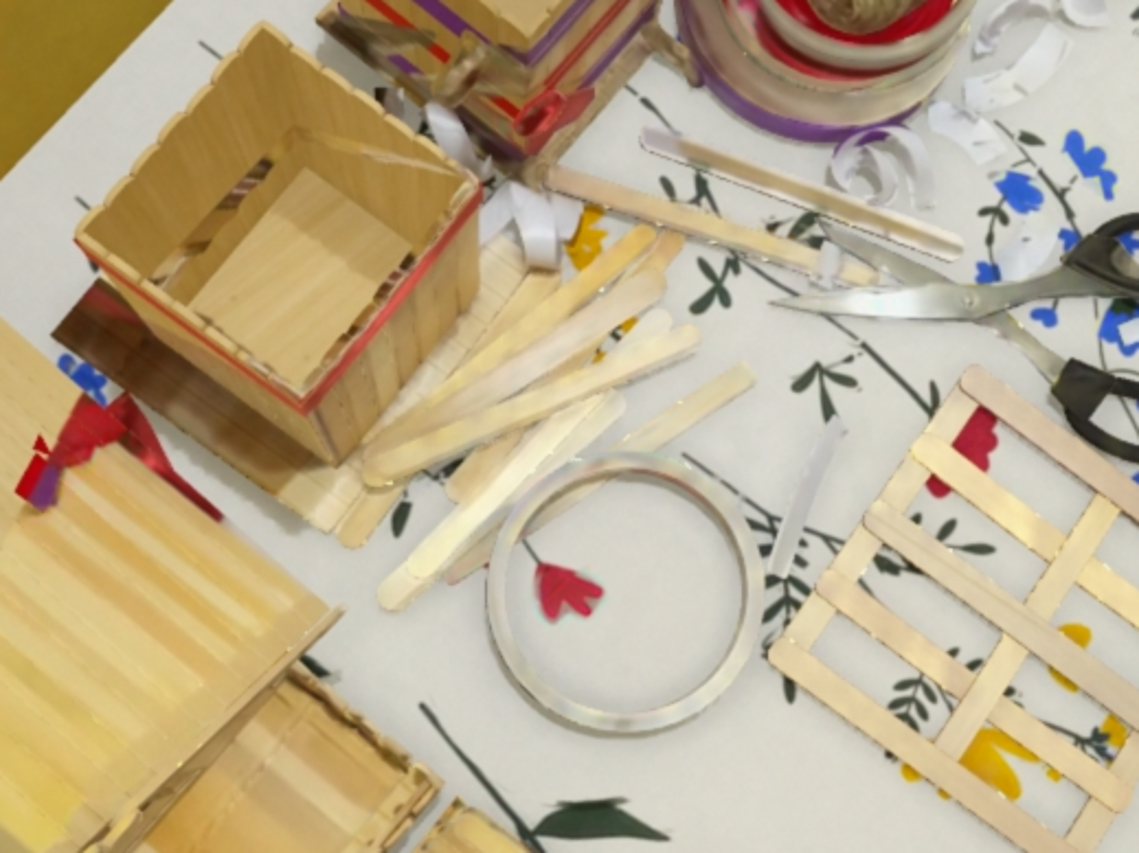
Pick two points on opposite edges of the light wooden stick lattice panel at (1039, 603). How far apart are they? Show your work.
Physical size ≈ 11.2 cm
Edge pixels: (915, 770), (1132, 479)
Size in pixels = sqrt((1132 - 915)^2 + (770 - 479)^2) = 363 px
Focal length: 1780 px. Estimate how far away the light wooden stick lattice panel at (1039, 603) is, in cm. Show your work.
Depth = focal length * physical size / size in pixels = 1780 * 11.2 / 363 = 54.9 cm
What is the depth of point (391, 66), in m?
0.55
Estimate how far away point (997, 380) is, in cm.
55.0
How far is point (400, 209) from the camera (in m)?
0.50
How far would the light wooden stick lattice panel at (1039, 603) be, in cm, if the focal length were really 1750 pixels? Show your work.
Depth = focal length * physical size / size in pixels = 1750 * 11.2 / 363 = 54.0 cm
